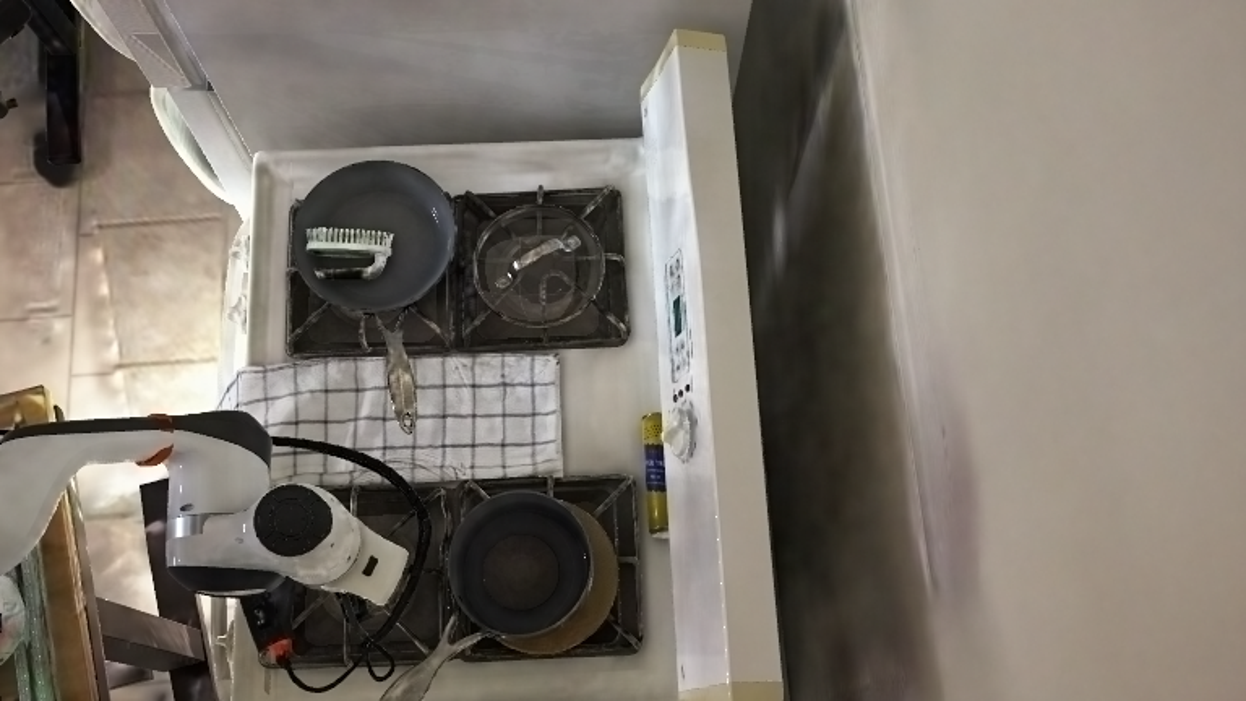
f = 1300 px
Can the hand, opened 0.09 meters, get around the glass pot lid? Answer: No
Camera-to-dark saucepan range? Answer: 1.5 meters
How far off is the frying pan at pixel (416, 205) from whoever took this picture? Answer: 1.7 meters
